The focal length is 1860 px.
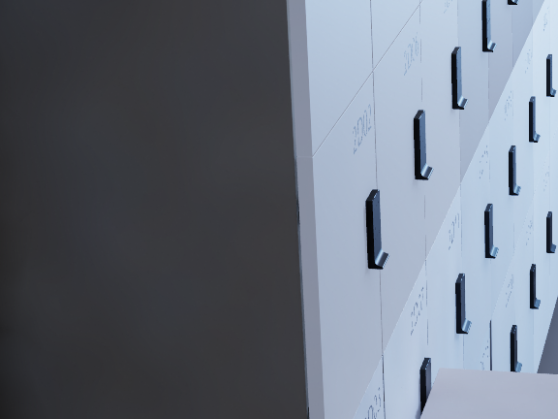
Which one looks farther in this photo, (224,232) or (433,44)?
(433,44)

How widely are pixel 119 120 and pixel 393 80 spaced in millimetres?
589

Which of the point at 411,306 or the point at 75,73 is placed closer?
the point at 75,73

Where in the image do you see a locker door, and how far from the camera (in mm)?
(341, 288), 2459 mm

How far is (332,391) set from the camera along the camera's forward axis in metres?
2.430

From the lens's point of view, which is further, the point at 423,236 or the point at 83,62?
the point at 423,236

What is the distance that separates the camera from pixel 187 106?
2.285m

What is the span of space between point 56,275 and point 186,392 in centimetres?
22.7

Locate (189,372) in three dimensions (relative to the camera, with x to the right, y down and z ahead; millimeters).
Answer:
(-116, 212, 2414)

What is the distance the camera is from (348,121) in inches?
96.92

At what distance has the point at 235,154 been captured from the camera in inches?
90.22

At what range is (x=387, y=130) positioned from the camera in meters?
2.736

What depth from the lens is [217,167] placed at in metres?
2.303

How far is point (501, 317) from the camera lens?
4111 millimetres

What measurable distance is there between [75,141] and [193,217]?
177mm

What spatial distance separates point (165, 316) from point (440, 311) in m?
0.981

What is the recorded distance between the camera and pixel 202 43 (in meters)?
2.251

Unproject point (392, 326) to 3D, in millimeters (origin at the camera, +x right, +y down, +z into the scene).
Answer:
(173, 178, 2832)
